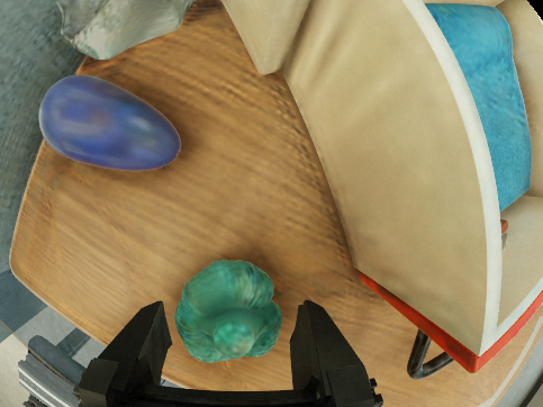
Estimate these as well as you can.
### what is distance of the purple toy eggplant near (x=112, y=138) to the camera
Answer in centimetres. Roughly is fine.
8

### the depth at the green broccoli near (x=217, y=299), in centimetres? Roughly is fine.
10

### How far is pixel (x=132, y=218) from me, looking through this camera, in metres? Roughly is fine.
0.11

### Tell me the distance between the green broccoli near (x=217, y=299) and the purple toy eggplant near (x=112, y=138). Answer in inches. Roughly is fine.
3

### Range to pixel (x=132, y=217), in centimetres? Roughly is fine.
11

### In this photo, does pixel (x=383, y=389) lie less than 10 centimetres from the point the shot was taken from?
No.

